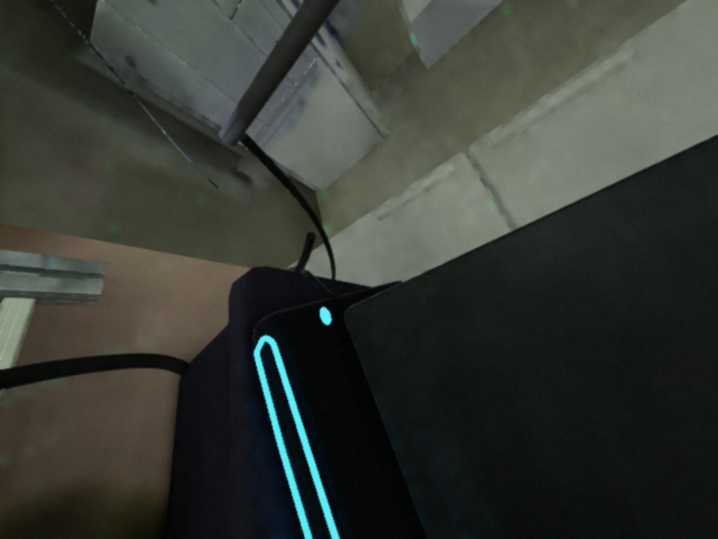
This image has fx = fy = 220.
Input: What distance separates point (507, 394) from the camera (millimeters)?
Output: 106
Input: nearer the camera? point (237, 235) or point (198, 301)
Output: point (198, 301)
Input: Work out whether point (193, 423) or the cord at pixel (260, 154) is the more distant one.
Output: point (193, 423)
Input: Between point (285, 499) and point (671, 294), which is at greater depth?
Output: point (285, 499)
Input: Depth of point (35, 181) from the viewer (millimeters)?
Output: 780
